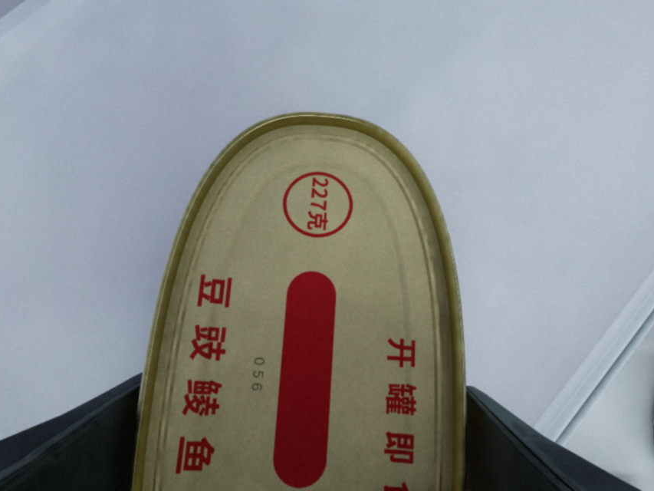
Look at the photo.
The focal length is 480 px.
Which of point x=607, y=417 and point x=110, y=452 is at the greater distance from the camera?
Point x=607, y=417
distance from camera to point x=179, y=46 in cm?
22.9 cm
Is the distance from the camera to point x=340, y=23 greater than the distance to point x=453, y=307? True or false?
True
